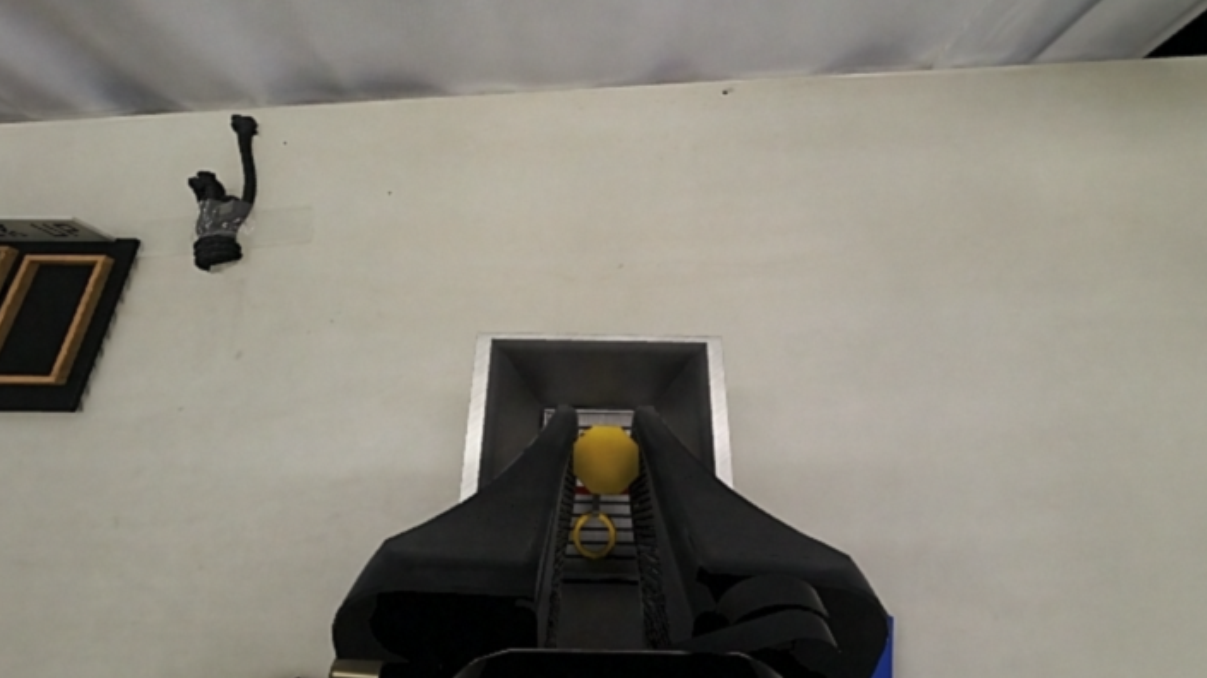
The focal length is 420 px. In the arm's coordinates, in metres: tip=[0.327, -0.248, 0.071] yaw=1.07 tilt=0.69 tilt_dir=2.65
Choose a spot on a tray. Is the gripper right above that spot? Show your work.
Tray: pixel (5, 355)
Spot straight below the gripper: (598, 459)
Error right in the image ≈ -0.381 m
Error up in the image ≈ 0.049 m
Image right, in the arm's axes = (cos(yaw), sin(yaw)) = (cos(1.07), sin(1.07)) = (0.480, 0.877)
Image up, in the arm's axes = (-sin(yaw), cos(yaw)) = (-0.877, 0.480)
Move = error right × image right + error up × image up = -0.381 × (0.480, 0.877) + 0.049 × (-0.877, 0.480) = (-0.226, -0.311) m
Goal = tip + move = (0.327, -0.248) + (-0.226, -0.311) = (0.101, -0.559) m
Distance to move = √((-0.226)² + (-0.311)²) = 0.384 m
Lined up (within 0.02 m)? 0.384 ≥ 0.02, so no
